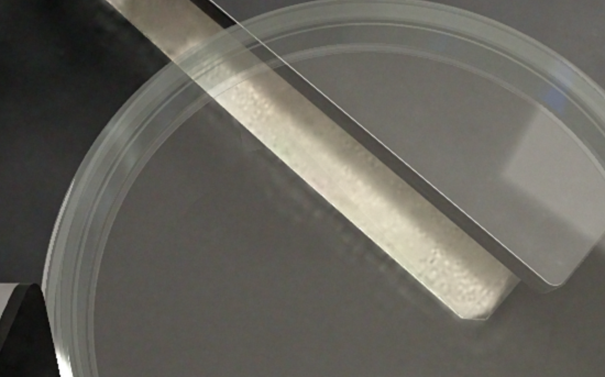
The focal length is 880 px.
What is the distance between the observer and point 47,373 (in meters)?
0.110

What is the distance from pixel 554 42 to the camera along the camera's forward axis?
0.163 meters

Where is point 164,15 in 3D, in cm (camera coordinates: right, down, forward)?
(-5.5, -6.8, 34.8)

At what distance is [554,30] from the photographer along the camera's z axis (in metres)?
0.164

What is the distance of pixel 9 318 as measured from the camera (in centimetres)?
9.8

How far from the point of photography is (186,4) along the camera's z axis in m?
0.344

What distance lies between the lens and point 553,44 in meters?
0.163

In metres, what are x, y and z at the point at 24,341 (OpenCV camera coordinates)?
(-0.032, 0.017, 0.101)

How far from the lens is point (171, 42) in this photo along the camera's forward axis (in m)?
0.350

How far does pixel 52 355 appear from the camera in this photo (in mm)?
112

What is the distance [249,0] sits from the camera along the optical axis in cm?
16.7
